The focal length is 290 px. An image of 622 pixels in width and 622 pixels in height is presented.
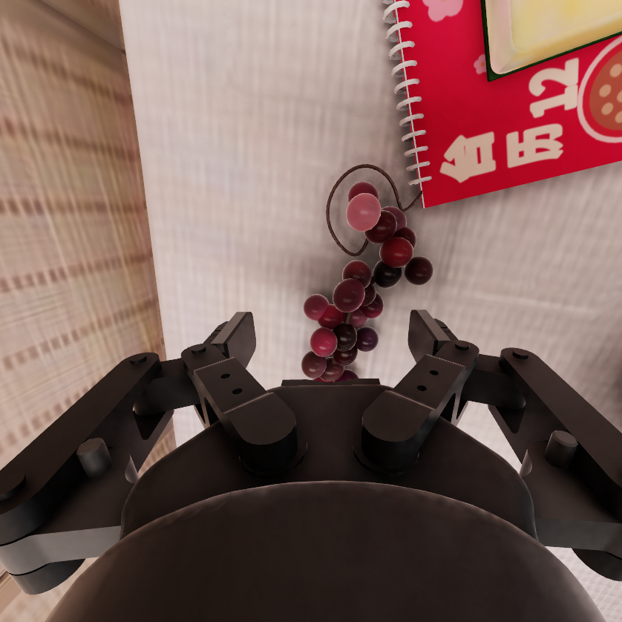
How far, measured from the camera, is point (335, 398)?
8.1 centimetres

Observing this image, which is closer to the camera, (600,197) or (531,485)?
(531,485)

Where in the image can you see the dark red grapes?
(367, 212)

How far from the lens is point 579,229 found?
0.165 m

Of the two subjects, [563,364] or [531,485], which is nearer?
[531,485]

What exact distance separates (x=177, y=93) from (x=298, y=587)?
243mm

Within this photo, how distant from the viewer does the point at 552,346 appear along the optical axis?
0.190 m

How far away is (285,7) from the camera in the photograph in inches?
6.51

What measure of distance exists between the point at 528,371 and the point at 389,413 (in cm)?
5.7

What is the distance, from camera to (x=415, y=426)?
0.190ft

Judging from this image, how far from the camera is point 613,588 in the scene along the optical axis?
0.822 feet

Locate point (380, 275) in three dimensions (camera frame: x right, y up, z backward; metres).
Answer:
(0.044, 0.021, -0.174)

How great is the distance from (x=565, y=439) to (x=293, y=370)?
195 mm

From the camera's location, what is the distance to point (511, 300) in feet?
0.611

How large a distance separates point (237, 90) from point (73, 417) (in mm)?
191

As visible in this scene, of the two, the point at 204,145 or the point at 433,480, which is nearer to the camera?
the point at 433,480

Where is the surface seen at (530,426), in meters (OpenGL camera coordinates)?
(0.065, -0.034, -0.077)

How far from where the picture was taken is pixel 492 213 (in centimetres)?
17.3
